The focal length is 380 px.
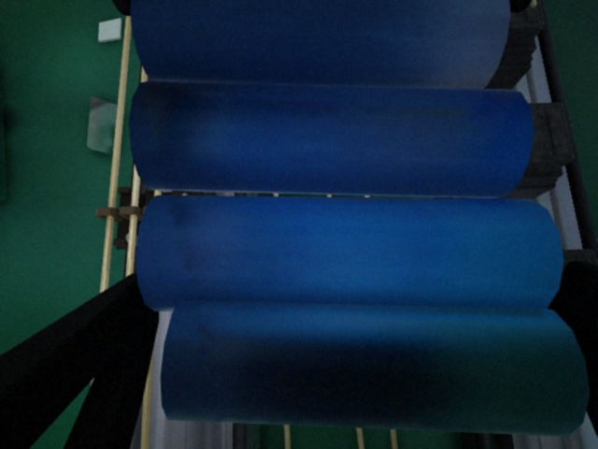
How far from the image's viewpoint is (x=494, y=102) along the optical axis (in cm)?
7.8

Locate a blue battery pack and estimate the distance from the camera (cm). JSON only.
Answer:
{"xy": [268, 297], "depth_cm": 7.3}

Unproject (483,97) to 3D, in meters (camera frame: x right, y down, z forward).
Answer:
(0.039, -0.027, 0.079)

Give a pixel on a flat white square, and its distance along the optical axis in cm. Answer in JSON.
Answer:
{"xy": [110, 27], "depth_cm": 25.8}

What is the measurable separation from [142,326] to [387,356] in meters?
0.050

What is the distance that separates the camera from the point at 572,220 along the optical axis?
0.185 meters

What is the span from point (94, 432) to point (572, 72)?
30.5 centimetres

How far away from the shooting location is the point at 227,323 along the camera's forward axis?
0.226 feet

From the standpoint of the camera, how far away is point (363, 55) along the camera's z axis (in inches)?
3.40

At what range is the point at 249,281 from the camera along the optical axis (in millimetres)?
71

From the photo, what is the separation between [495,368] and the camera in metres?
0.066

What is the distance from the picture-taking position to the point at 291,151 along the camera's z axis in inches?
3.04

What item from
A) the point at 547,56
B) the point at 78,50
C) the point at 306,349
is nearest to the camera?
the point at 306,349

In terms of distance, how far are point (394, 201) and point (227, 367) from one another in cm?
4.5

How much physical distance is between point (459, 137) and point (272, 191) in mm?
41

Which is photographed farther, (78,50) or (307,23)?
(78,50)

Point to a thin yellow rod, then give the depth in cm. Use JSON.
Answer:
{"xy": [122, 79], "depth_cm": 16.8}

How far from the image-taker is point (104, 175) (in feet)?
0.765

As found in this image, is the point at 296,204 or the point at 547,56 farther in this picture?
the point at 547,56

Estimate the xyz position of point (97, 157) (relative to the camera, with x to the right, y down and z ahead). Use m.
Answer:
(-0.126, -0.042, 0.236)
